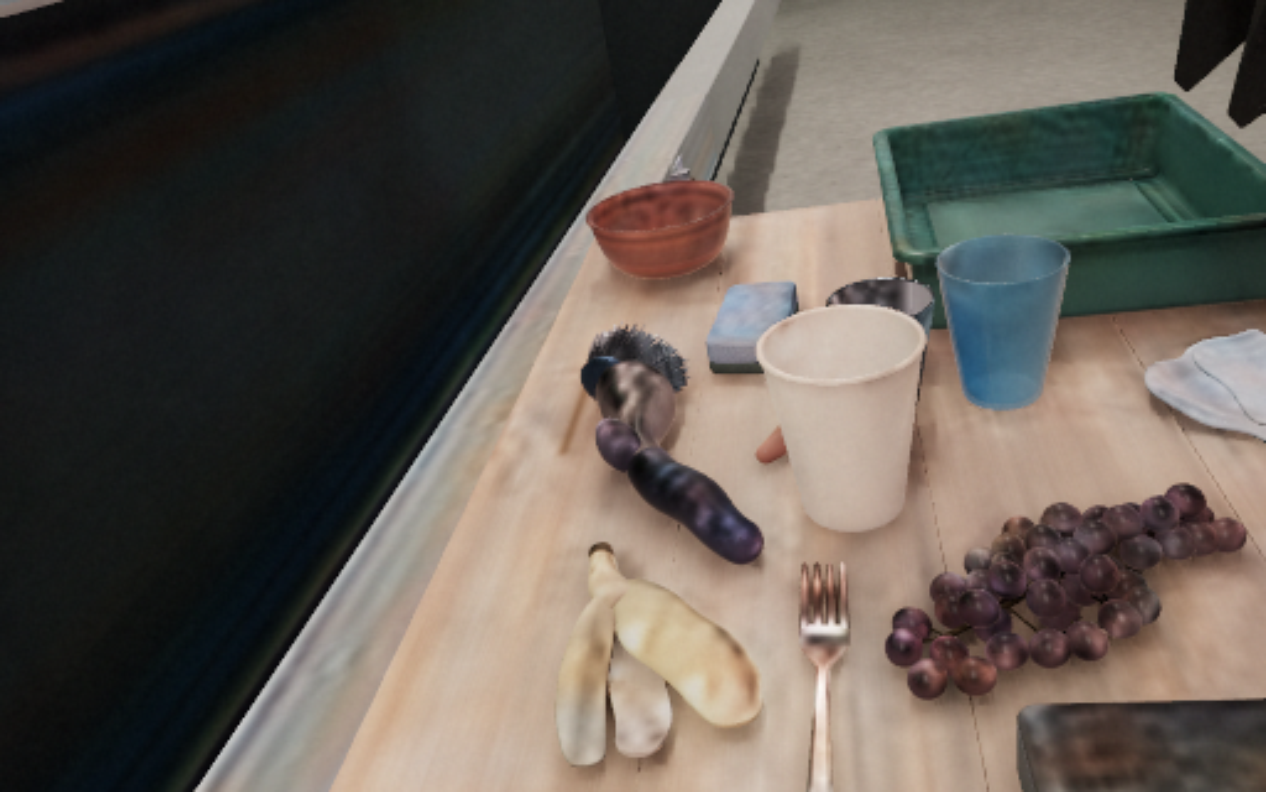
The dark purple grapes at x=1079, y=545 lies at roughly 0.493 m from the camera.
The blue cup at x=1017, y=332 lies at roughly 0.623 m from the camera.
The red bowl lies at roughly 1.025 m from the camera.
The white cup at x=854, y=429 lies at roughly 0.533 m from the camera.
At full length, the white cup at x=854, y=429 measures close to 0.131 m.
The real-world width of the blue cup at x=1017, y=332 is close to 0.065 m.
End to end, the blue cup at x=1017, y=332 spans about 0.115 m.
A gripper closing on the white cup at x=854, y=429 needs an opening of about 0.074 m.
